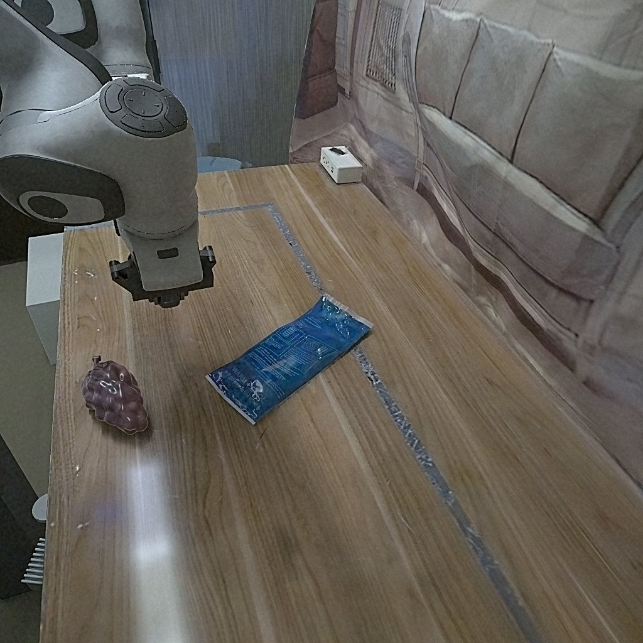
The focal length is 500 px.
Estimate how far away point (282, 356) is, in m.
0.813
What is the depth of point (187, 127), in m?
0.448
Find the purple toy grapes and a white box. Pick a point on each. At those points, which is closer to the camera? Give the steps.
Purple toy grapes: at (108, 384), depth ≈ 69.5 cm
White box: at (338, 159), depth ≈ 133.8 cm
Depths: 69.5 < 133.8
Answer: purple toy grapes
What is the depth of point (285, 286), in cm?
98.3
